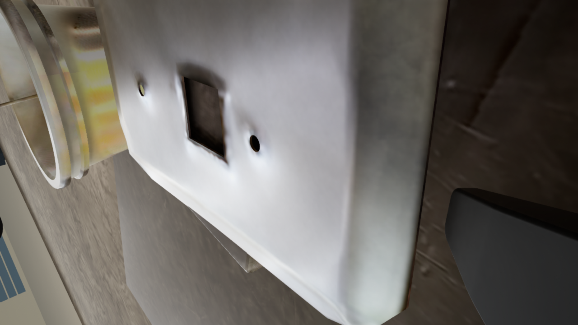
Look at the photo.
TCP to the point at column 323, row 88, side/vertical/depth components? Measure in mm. Right 19 millimeters, up 20 millimeters, forward 10 millimeters
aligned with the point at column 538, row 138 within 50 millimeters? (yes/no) No
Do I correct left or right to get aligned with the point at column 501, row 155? Right
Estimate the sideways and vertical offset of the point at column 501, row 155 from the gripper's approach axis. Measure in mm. Right 78 millimeters, down 13 millimeters
